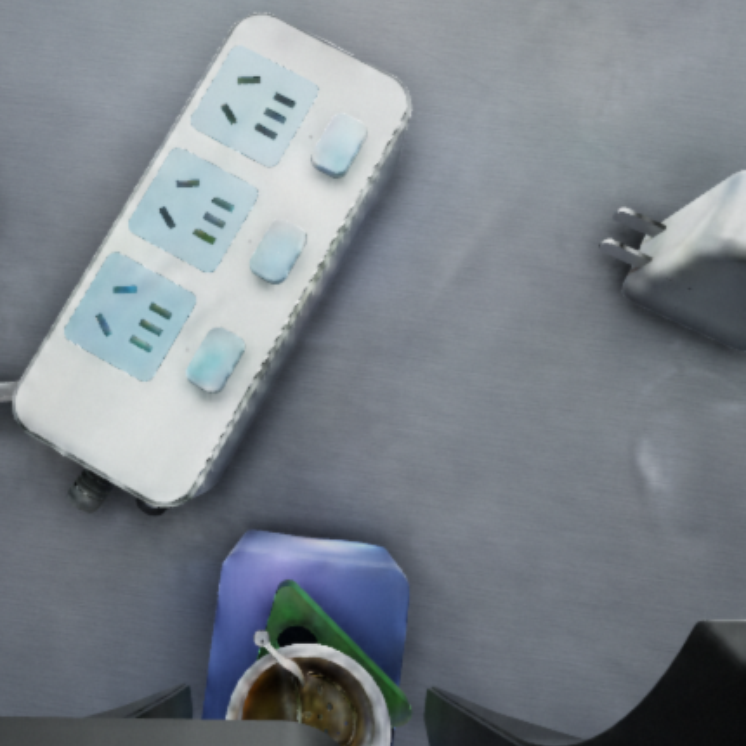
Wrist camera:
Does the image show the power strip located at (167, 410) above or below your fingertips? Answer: above
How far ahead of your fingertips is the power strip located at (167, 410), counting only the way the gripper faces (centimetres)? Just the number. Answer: 5.8
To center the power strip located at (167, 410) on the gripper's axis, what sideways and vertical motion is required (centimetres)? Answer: 4.7 left; 6.0 up
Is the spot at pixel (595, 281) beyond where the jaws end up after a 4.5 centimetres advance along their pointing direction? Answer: yes
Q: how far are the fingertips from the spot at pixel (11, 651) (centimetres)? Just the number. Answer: 12.6
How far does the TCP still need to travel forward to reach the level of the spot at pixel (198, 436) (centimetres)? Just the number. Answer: 5.4
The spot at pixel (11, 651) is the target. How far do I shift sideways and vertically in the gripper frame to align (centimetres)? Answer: 11.2 left; 3.3 down
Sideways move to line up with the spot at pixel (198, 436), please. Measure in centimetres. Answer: 3.6 left
